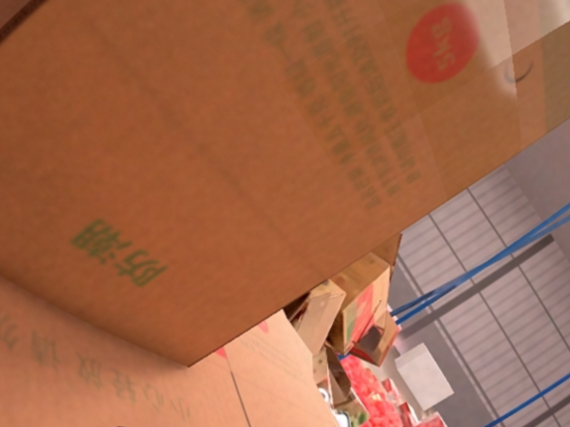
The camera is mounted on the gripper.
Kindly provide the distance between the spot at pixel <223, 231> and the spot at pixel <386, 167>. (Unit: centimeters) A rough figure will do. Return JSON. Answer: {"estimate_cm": 8}
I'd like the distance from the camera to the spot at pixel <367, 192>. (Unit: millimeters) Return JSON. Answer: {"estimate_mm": 214}
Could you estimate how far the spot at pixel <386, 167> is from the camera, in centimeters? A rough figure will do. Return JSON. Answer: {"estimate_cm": 21}
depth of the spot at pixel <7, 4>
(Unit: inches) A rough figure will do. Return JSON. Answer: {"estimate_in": 5}
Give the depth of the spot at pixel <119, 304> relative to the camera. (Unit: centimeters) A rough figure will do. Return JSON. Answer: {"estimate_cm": 20}
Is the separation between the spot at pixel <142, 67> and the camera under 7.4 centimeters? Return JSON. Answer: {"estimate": false}
